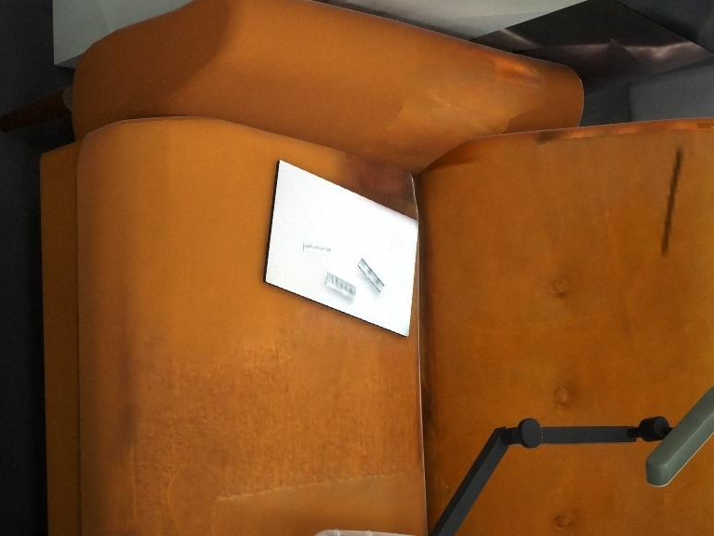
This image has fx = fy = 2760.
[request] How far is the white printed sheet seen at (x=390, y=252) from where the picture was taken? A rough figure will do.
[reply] 4.2 m
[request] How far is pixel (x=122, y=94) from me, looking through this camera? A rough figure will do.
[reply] 4.1 m
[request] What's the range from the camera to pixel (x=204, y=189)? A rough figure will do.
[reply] 4.0 m
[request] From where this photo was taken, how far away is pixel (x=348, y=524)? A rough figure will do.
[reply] 4.1 m
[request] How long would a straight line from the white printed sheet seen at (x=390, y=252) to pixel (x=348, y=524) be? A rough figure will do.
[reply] 0.4 m
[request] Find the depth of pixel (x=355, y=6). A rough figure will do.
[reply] 4.2 m
